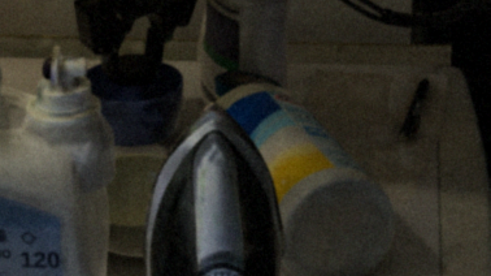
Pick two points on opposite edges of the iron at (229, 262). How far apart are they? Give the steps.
Real size ≈ 10.9 cm
Edge pixels: (146, 270), (283, 258)
Size in pixels = √((283 - 146)² + (270 - 258)²) = 138 px
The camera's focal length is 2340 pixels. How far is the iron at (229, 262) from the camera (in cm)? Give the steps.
Depth = focal length × real size / size in pixels = 2340 × 10.9 / 138 = 184.8 cm
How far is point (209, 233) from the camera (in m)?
1.778
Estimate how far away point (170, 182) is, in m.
1.829
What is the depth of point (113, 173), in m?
1.950
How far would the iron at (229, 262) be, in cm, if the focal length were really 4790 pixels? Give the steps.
Depth = focal length × real size / size in pixels = 4790 × 10.9 / 138 = 378.3 cm
